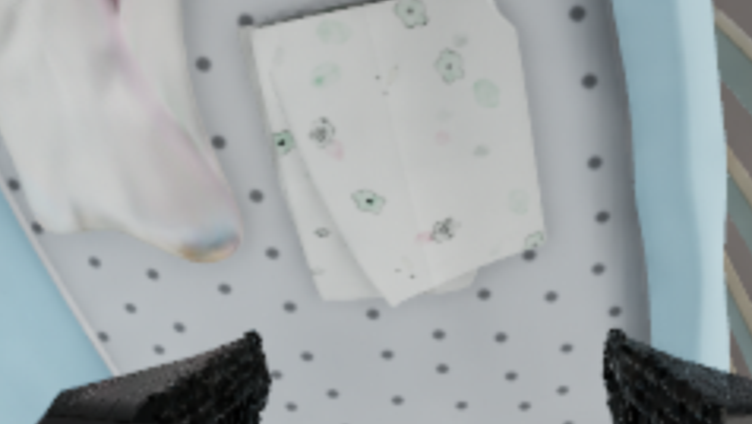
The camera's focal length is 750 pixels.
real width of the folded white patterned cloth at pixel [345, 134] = 14.7 cm
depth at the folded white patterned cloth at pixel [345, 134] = 40.7 cm
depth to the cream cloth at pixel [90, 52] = 35.2 cm
